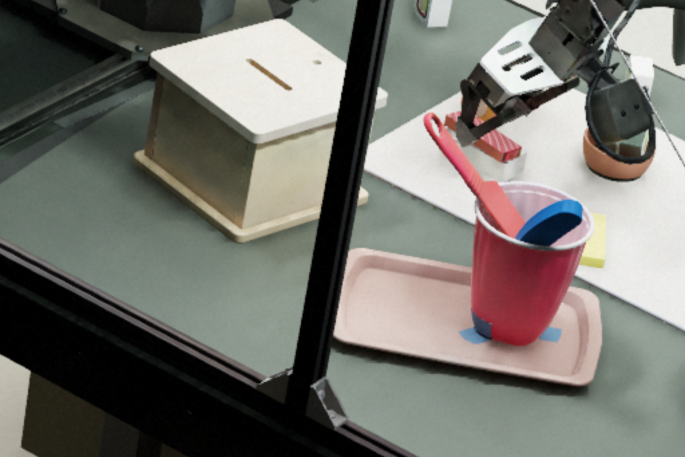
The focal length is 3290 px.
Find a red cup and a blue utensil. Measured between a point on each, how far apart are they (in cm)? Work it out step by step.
Red cup: pixel (531, 290), depth ≈ 266.3 cm
Blue utensil: pixel (561, 219), depth ≈ 260.9 cm
Gap across the image ≈ 6.5 cm
Depth gap = 266.3 - 260.9 = 5.4 cm
Distance = sqrt(gap across the image^2 + depth gap^2) = sqrt(6.5^2 + 5.4^2) = 8.5 cm
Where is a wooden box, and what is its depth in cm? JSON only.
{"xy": [264, 91], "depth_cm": 279.2}
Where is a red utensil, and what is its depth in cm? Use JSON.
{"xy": [506, 211], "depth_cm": 269.9}
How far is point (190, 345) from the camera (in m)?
2.607
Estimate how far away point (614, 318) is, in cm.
277.4
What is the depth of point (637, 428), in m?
2.634
